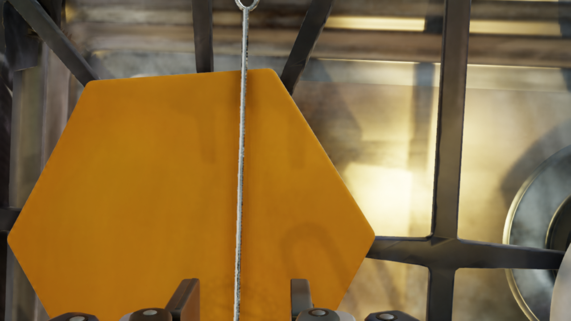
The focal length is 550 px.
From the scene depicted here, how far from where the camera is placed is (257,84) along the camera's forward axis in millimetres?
276

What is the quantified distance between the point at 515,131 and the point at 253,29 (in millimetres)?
174

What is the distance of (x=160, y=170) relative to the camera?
28.3cm

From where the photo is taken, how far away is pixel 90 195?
11.35 inches

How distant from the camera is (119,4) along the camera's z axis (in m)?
0.34

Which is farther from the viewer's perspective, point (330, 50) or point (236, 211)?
point (330, 50)

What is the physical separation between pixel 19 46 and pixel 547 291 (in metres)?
0.34

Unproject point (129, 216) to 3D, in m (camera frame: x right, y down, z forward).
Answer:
(-0.081, 0.029, 0.286)

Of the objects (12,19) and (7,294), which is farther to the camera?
(7,294)

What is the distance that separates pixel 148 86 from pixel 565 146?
0.25 m

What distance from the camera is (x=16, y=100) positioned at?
0.34 m

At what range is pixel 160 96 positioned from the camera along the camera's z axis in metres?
0.28

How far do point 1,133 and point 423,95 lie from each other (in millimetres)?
249

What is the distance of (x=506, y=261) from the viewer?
0.884ft

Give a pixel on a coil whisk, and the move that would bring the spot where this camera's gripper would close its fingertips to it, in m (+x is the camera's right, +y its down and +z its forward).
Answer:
(237, 242), offset (-0.009, -0.013, 0.064)

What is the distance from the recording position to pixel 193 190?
282 millimetres

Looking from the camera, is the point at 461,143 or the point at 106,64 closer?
the point at 461,143

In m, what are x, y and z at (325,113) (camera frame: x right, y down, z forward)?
(0.026, -0.031, 0.354)
